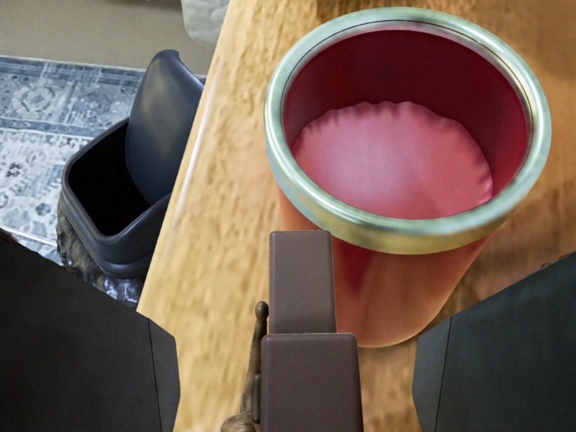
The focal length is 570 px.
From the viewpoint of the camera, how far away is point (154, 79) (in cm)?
73.1

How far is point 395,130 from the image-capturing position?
201mm

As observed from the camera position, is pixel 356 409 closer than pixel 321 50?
Yes

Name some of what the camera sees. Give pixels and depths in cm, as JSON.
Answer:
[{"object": "red candle jar", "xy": [396, 91], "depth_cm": 18.9}]

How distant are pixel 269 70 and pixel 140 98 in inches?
19.28

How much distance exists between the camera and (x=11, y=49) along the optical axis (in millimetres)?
1567

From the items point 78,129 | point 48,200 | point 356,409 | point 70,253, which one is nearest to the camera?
point 356,409

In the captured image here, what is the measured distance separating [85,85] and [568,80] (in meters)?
1.399

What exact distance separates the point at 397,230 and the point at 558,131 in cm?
19.2

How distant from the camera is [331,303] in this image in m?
0.101

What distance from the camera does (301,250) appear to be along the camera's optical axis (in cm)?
10.6

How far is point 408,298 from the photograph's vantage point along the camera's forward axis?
6.87 inches

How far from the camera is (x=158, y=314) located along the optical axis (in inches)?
9.57

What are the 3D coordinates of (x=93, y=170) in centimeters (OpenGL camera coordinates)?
(-28.9, 6.7, -84.5)

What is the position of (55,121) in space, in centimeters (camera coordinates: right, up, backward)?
(-58.8, 24.0, -143.8)

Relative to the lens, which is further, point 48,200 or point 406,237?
point 48,200

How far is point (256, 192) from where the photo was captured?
10.65 inches

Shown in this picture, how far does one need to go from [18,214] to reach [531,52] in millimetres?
1258
